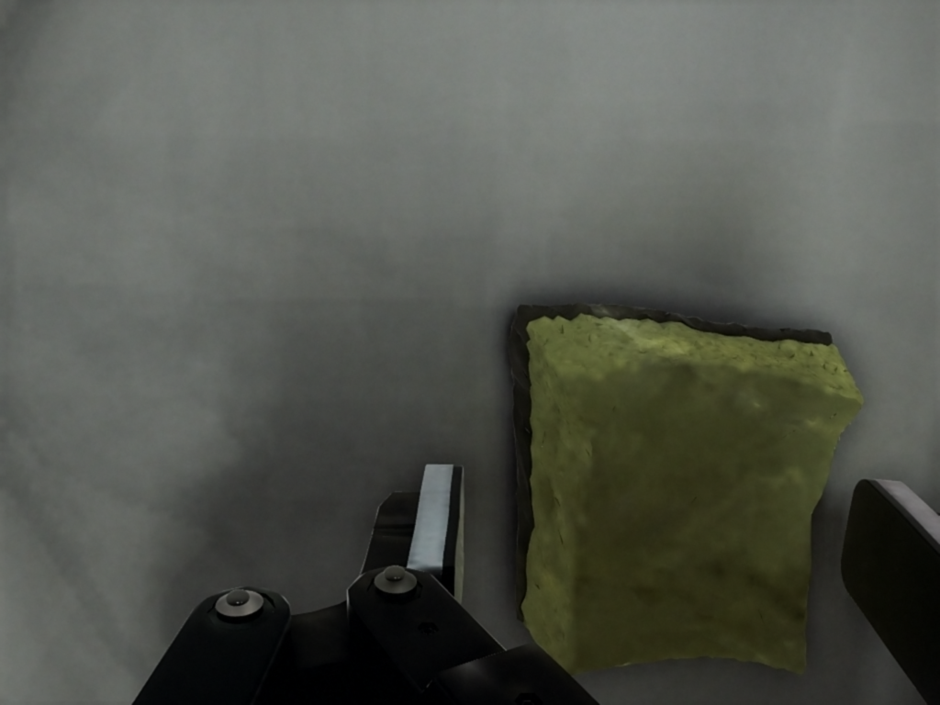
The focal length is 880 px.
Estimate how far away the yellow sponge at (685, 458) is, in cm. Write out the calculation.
Real size ≈ 6.3 cm
Endpoints: (685, 316), (686, 657)
Apparent size = √((686 − 685)² + (657 − 316)²) = 341 px
Depth = focal length × real size / apparent size = 880 × 6.3 / 341 = 16.3 cm
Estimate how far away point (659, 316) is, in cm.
15.7
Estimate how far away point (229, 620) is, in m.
0.10
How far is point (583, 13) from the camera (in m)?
0.15
